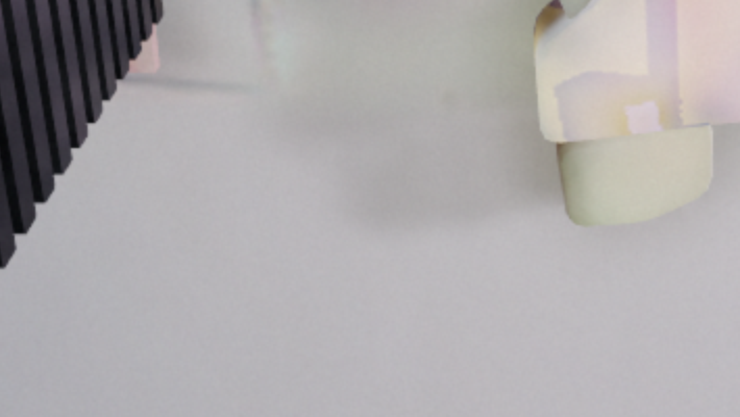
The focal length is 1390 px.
Which of the spot at (732, 297) and the spot at (113, 63) is at the front, depth-wise?
The spot at (113, 63)
What is the distance between the camera and the spot at (390, 40)? Report lengths in cm.
22.0 cm
What depth does the camera see the spot at (382, 19) at? Report lengths in cm.
21.9 cm
In three-dimensional space, how far apart are the spot at (732, 297) and the spot at (611, 136)? Report lengths in cm.
4.7 cm
